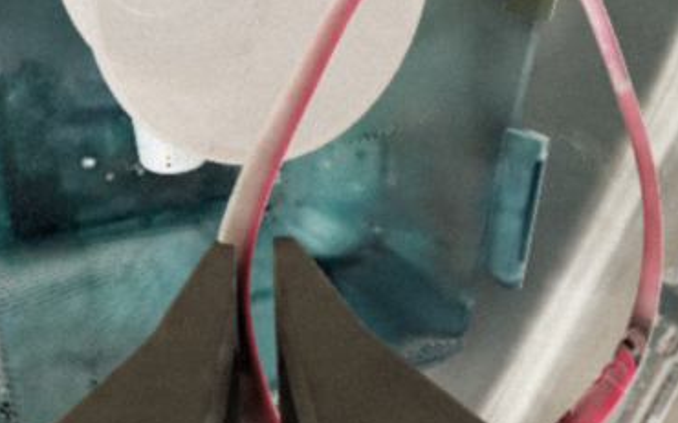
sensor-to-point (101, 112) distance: 13.5 inches
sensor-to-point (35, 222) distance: 13.5 inches
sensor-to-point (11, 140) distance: 12.7 inches
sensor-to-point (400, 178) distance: 14.4 inches
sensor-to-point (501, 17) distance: 12.6 inches
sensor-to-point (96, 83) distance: 13.2 inches
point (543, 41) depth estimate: 15.3 inches
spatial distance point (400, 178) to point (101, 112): 5.2 inches
